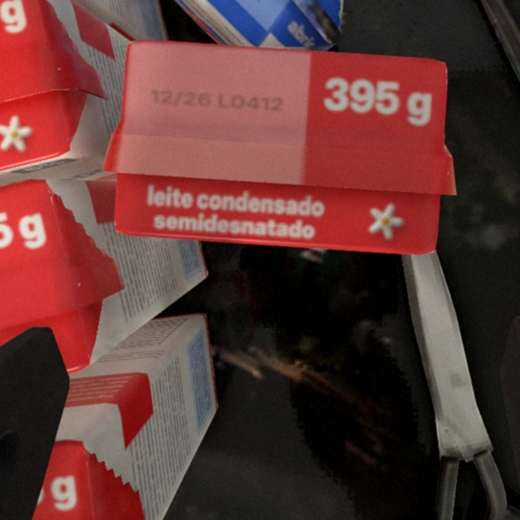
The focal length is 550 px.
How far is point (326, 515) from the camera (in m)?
0.224
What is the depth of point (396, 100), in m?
0.112
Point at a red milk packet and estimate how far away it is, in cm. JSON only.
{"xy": [212, 120], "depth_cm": 11.2}
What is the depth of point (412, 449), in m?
0.224
